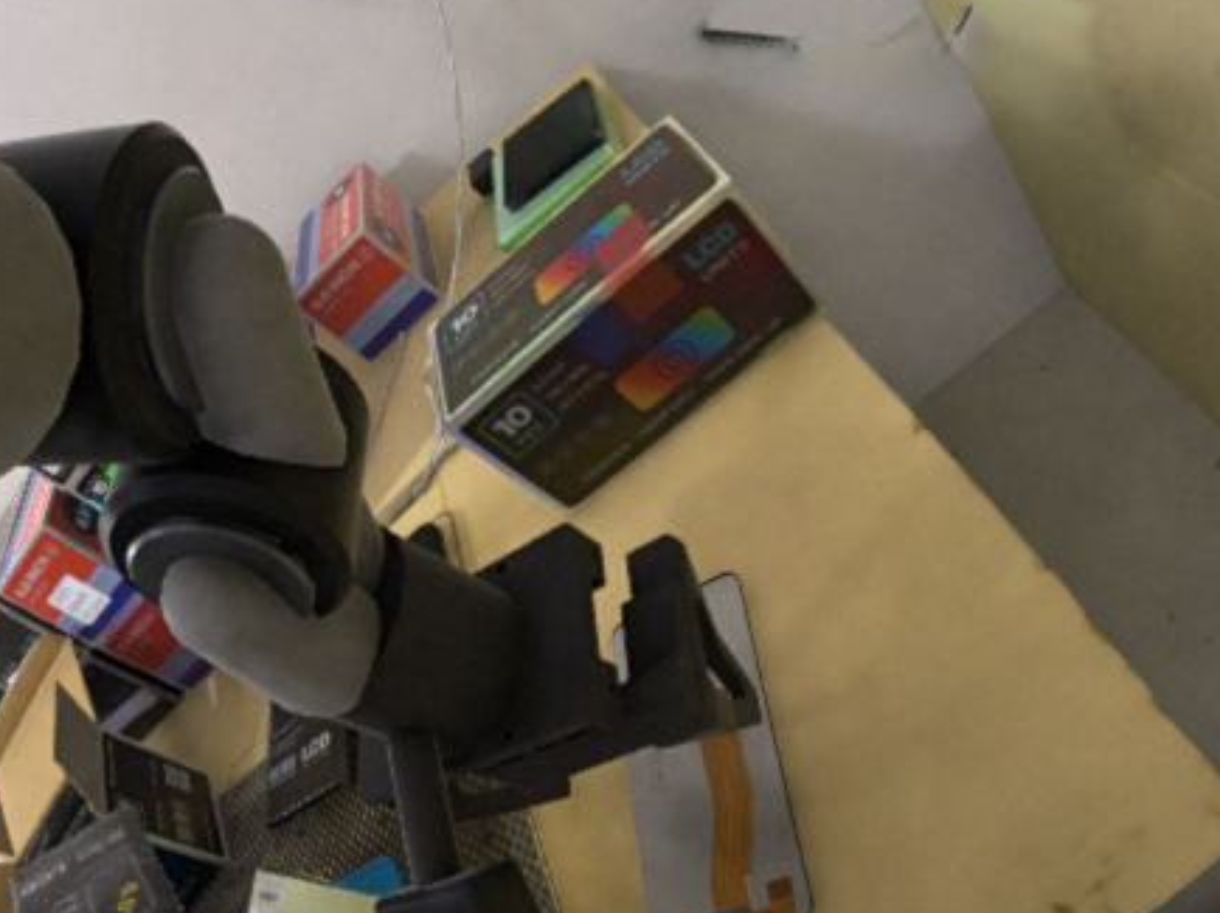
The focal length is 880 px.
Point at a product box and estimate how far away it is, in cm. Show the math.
Pixel: (636, 290)
Edge pixels: (464, 446), (752, 205)
Size in pixels = sqrt((752 - 464)**2 + (446 - 205)**2) = 376 px
True size ~ 18.1 cm
Depth = focal length * true size / size in pixels = 880 * 18.1 / 376 = 42.4 cm
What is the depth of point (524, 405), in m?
0.415
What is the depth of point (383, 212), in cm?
73.3
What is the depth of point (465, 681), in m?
0.218
